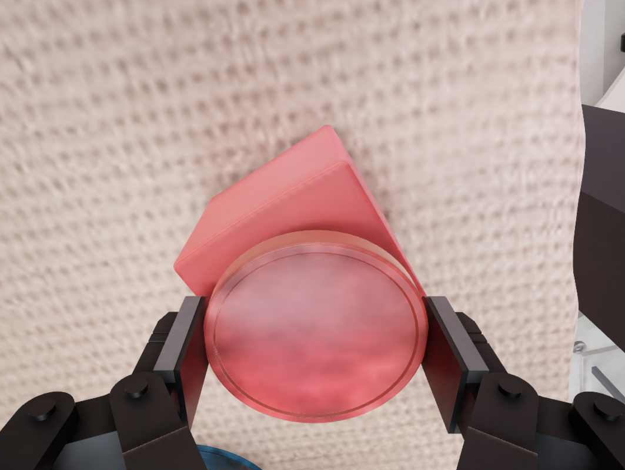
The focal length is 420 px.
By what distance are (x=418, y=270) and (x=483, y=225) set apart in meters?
0.040

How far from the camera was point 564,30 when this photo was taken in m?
0.186

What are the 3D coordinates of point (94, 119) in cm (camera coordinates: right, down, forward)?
(-10.1, -5.3, 19.2)

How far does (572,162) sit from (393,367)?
146 mm

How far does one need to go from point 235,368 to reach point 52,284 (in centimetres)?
15.1

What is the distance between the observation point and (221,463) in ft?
0.911

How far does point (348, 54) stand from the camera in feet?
0.609

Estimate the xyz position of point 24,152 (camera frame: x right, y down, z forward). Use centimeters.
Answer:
(-13.8, -3.9, 19.7)

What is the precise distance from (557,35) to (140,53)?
0.179m

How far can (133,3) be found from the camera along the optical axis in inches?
6.86

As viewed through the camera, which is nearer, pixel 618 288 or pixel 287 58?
pixel 287 58

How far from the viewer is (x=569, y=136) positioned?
0.204 m

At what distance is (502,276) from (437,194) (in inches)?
2.52

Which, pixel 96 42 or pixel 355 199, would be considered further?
pixel 96 42

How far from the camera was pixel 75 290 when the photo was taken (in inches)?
8.97

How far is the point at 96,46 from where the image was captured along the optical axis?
0.590ft

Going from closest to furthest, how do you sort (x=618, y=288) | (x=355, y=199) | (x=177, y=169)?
(x=355, y=199), (x=177, y=169), (x=618, y=288)

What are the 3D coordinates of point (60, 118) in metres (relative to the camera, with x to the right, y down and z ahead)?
(-0.116, -0.054, 0.191)

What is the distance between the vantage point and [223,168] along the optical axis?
20.4cm

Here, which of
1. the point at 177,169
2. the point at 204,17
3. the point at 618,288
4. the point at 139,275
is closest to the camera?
the point at 204,17

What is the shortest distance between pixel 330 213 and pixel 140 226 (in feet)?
0.400

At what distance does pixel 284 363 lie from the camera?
0.134 metres

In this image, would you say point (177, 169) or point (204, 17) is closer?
point (204, 17)
